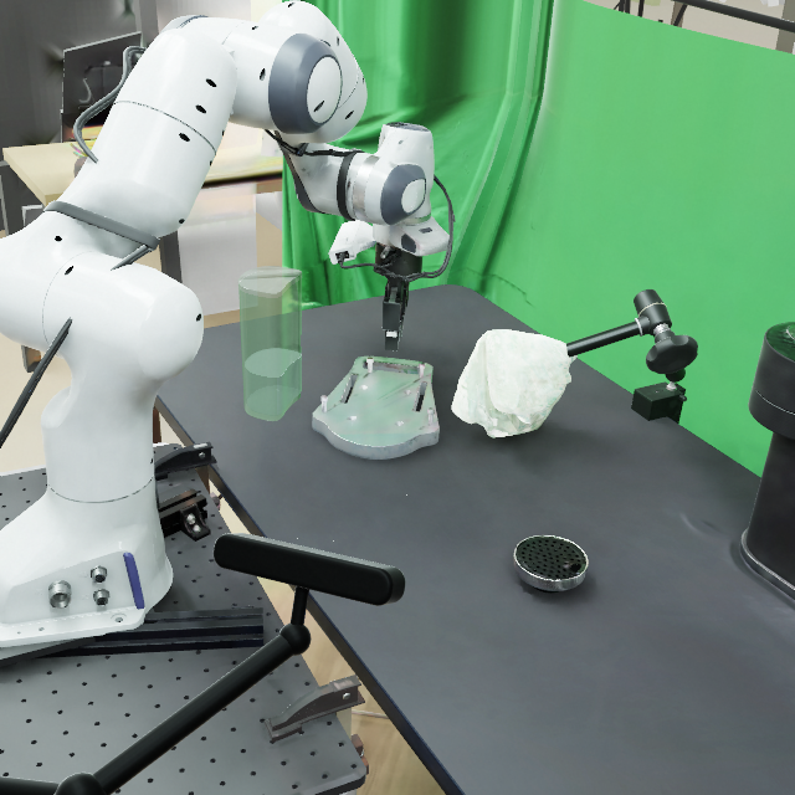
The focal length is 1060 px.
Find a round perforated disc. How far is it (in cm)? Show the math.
Pixel: (549, 569)
Edges: (518, 558), (586, 558)
Size in the image = 586 - 518 = 68 px
Real size ≈ 8.2 cm
Depth = focal length · real size / size in the image = 1060 · 8.2 / 68 = 127.8 cm
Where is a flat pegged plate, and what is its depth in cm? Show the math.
Pixel: (389, 431)
Edges: (317, 408), (436, 408)
Size in the image = 436 - 317 = 119 px
Real size ≈ 18.0 cm
Depth = focal length · real size / size in the image = 1060 · 18.0 / 119 = 160.3 cm
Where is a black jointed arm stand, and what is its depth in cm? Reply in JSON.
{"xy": [666, 359], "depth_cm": 143.4}
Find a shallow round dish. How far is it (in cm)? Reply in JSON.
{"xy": [534, 581], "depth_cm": 124.4}
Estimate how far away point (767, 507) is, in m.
1.297
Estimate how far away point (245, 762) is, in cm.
101.0
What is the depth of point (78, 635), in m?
1.109
